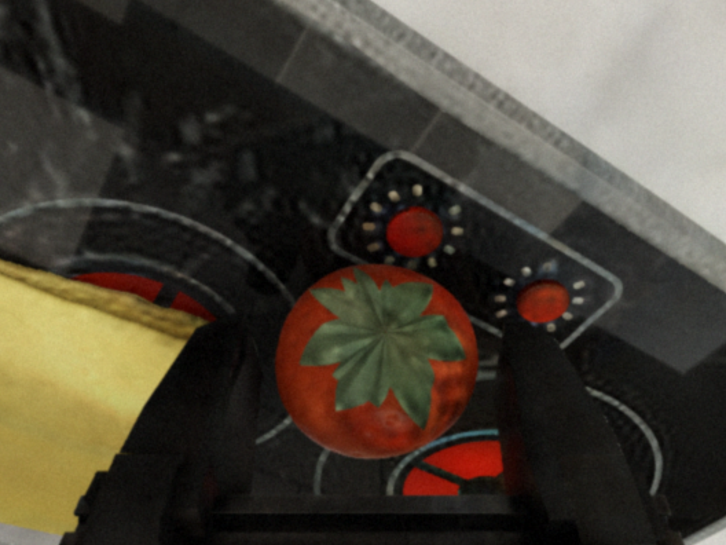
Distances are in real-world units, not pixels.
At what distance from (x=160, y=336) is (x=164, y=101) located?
5.6 centimetres

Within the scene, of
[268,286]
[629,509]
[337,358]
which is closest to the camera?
[629,509]

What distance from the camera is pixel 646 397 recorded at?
0.529 feet

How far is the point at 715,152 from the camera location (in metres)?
0.121

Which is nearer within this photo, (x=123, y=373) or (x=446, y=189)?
(x=446, y=189)

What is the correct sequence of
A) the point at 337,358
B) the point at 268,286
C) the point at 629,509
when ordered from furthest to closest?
the point at 268,286
the point at 337,358
the point at 629,509

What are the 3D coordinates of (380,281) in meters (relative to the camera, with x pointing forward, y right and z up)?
(0.121, 0.003, -0.002)

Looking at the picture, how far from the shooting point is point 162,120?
0.387 feet

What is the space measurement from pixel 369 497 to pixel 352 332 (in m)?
0.030

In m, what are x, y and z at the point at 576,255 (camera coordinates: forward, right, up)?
(0.134, 0.048, 0.004)

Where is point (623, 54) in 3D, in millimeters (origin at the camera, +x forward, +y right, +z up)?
(110, 48, 40)

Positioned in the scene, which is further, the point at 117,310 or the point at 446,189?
the point at 117,310

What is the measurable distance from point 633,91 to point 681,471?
0.125 metres

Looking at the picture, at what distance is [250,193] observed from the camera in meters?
0.127

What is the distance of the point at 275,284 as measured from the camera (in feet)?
0.465

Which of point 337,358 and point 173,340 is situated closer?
point 337,358

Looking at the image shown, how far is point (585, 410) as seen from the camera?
0.344 ft

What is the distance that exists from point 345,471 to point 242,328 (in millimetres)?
81

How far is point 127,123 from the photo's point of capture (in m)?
0.119

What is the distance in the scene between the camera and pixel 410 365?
112mm

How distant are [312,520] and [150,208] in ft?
0.237

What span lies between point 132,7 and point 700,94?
0.347ft

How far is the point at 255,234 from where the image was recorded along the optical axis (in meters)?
0.134
